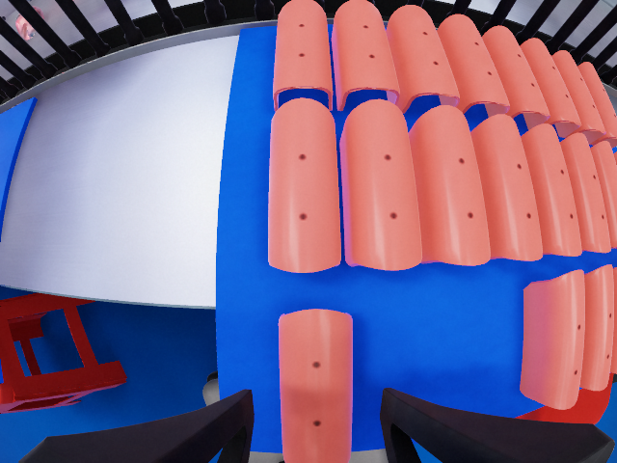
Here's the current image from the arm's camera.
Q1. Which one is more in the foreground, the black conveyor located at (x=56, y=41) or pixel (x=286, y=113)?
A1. Pixel (x=286, y=113) is in front.

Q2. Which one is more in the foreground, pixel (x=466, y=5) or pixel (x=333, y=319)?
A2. Pixel (x=333, y=319) is in front.

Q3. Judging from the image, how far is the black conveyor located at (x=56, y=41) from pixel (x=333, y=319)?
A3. Estimated: 317 mm.

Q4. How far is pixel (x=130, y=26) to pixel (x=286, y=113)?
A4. Just about 188 mm.

